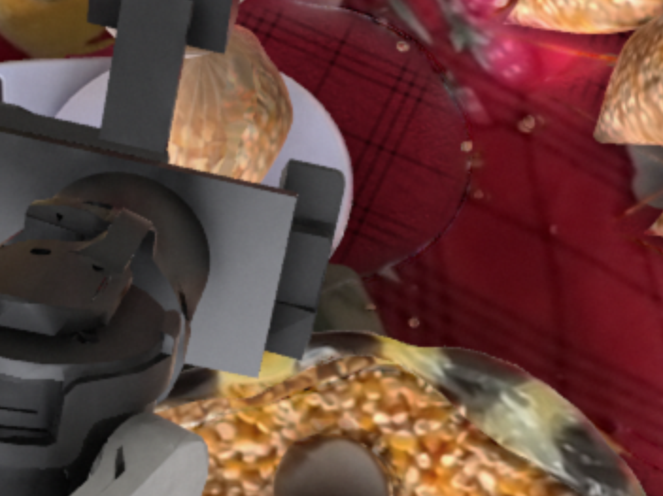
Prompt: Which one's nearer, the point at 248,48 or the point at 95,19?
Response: The point at 95,19 is nearer.

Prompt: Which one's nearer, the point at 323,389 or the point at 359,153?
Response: The point at 323,389 is nearer.

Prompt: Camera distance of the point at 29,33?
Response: It's roughly 28.0 inches from the lens.

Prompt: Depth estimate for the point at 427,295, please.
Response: Around 26.3 inches.

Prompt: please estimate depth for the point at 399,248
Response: About 26.7 inches from the camera.

